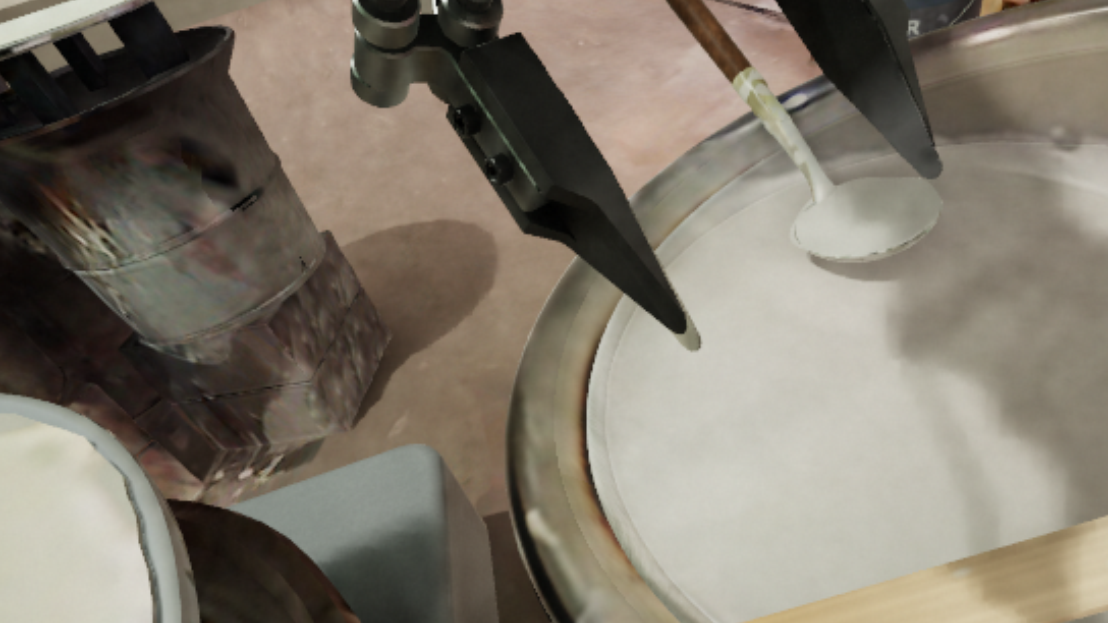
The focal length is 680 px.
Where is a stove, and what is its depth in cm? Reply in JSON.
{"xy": [80, 141], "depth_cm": 94.0}
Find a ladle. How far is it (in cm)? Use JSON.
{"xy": [887, 208], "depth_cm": 46.0}
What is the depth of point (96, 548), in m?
0.156
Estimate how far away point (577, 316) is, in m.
0.432
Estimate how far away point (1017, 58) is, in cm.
47.7
